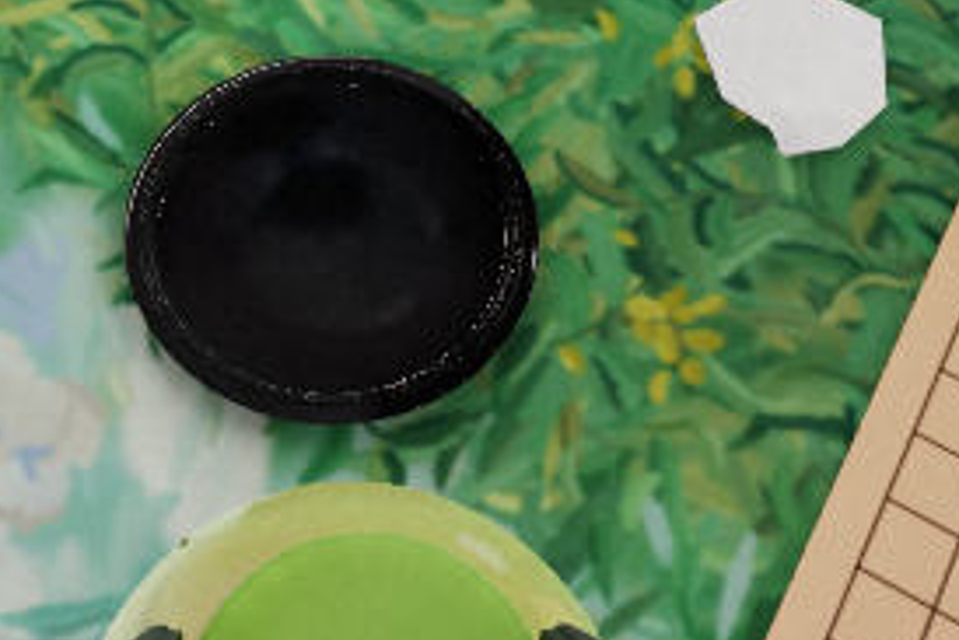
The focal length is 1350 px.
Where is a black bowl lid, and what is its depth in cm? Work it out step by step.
Location: (292, 197)
Opposite edges: (123, 241), (538, 241)
Apparent size = 538 - 123 = 415 px
Physical size: about 12.9 cm
Distance = focal length * physical size / apparent size = 1350 * 12.9 / 415 = 42.0 cm
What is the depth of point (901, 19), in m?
0.479
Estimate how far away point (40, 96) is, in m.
0.458
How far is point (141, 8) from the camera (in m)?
0.477
